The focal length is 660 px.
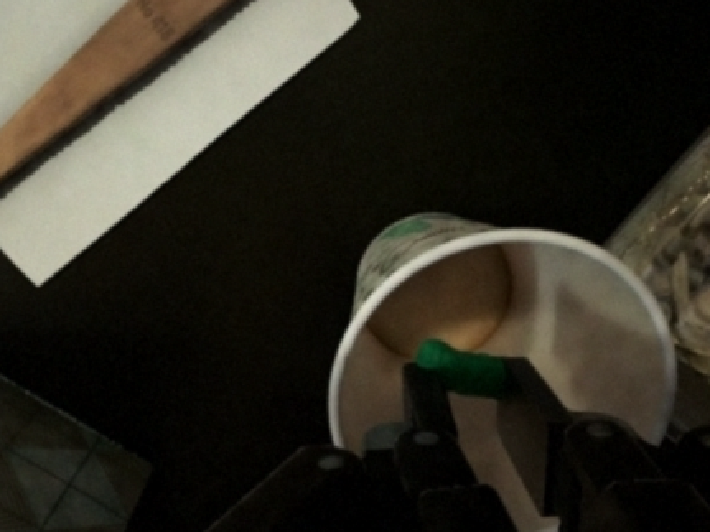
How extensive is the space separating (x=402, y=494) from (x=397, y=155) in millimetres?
172

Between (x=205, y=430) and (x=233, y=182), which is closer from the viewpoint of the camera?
(x=233, y=182)

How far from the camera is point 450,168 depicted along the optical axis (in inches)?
10.53

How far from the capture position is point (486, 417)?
9.14 inches

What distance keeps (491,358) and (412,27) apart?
14.4 centimetres

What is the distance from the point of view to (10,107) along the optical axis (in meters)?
0.25

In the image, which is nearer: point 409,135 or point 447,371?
point 447,371

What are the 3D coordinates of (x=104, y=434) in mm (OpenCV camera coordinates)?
(-111, 75, 286)

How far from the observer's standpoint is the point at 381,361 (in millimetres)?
256

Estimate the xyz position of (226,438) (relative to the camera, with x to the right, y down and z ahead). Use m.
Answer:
(-0.058, 0.078, 0.290)

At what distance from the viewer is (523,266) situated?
0.25 meters

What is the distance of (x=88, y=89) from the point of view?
0.789ft

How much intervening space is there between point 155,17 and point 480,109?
0.12m

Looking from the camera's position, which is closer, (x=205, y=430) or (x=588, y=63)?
(x=588, y=63)

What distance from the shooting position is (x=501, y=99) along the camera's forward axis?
262 millimetres

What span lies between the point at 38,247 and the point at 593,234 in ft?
0.74

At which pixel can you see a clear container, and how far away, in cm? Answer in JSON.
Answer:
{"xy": [674, 210], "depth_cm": 21.1}

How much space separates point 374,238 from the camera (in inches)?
10.72

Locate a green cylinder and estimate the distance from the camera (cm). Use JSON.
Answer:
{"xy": [463, 374], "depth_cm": 16.1}
